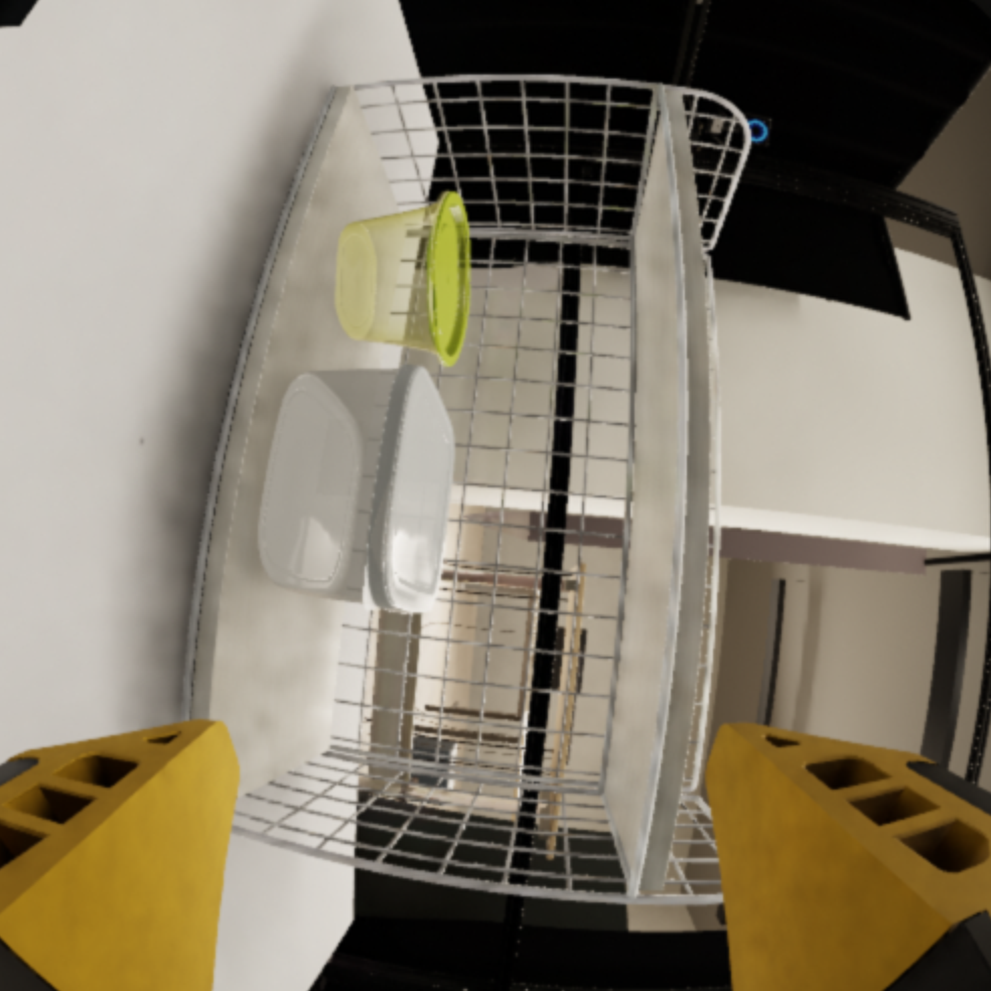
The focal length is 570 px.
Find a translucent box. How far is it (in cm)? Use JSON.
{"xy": [329, 528], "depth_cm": 22.6}
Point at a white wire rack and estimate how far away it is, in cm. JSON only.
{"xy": [262, 641], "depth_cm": 25.0}
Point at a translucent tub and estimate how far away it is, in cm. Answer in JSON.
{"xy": [371, 250], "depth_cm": 27.2}
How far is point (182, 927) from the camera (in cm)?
6.2
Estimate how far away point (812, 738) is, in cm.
7.8
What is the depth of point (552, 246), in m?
1.211
